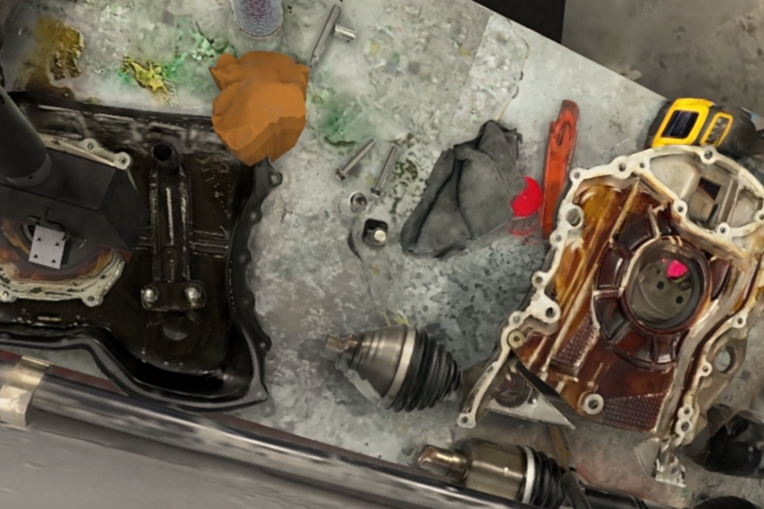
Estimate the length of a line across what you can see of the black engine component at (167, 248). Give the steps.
Physical size ≈ 23.2 cm
Opposite edges: (154, 145), (181, 355)
Size in pixels = √((181 - 154)² + (355 - 145)²) = 212 px
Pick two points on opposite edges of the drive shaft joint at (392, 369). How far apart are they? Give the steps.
Physical size ≈ 13.3 cm
Opposite edges: (347, 376), (456, 361)
Size in pixels = √((456 - 347)² + (376 - 361)²) = 110 px
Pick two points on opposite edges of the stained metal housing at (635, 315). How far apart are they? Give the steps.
Physical size ≈ 33.9 cm
Opposite edges: (583, 416), (721, 153)
Size in pixels = √((721 - 583)² + (416 - 153)²) = 297 px
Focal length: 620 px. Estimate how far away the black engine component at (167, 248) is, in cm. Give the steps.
Distance from the camera = focal length · physical size / size in pixels = 620 · 23.2 / 212 = 67.8 cm
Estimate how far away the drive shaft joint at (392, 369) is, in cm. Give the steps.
Distance from the camera = focal length · physical size / size in pixels = 620 · 13.3 / 110 = 75.0 cm
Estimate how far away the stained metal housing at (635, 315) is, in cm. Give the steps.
Distance from the camera = focal length · physical size / size in pixels = 620 · 33.9 / 297 = 70.8 cm
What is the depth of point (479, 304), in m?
0.82
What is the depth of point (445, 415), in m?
0.82
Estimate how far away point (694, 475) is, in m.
0.92
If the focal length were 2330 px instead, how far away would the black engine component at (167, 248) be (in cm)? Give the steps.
Distance from the camera = focal length · physical size / size in pixels = 2330 · 23.2 / 212 = 255.0 cm
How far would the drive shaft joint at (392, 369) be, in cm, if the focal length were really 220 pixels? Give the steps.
Distance from the camera = focal length · physical size / size in pixels = 220 · 13.3 / 110 = 26.6 cm
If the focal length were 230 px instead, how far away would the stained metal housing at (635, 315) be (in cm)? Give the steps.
Distance from the camera = focal length · physical size / size in pixels = 230 · 33.9 / 297 = 26.3 cm
